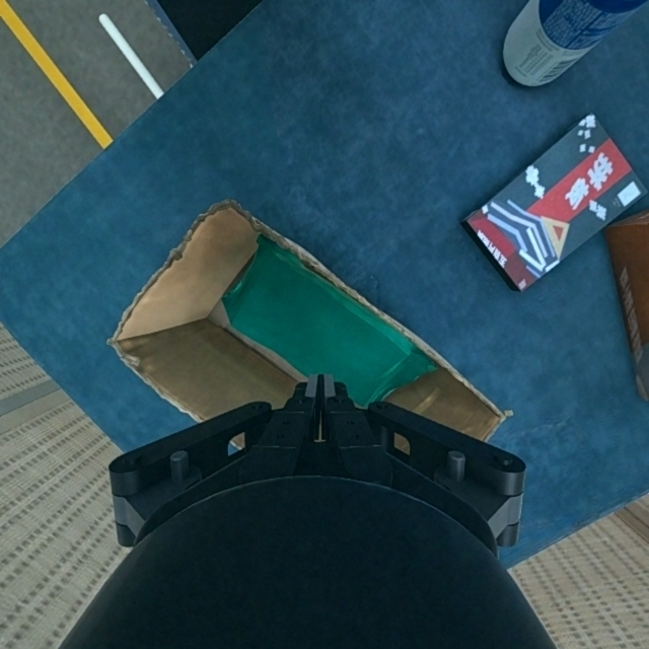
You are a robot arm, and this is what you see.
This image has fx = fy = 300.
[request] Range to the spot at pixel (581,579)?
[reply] 0.650 m
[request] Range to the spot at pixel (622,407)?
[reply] 0.351 m
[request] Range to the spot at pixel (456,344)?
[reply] 0.342 m
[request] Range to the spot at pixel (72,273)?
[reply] 0.338 m
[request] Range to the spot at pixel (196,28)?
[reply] 0.420 m
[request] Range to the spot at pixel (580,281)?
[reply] 0.325 m
